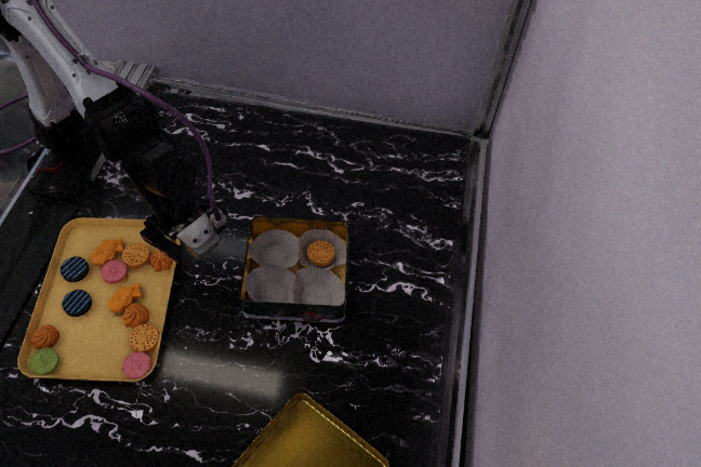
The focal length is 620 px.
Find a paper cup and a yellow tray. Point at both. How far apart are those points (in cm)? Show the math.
Paper cup: at (274, 251), depth ~ 110.3 cm
Yellow tray: at (100, 330), depth ~ 101.8 cm
Difference in the image plane ~ 30.9 cm
Depth difference = 110.3 - 101.8 = 8.5 cm
Total distance = sqrt(difference in the image plane**2 + depth difference**2) = sqrt(30.9**2 + 8.5**2) = 32.0 cm
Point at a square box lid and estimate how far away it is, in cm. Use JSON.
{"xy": [312, 449], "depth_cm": 90.3}
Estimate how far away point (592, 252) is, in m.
0.550
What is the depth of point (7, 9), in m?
0.810
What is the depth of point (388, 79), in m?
1.280
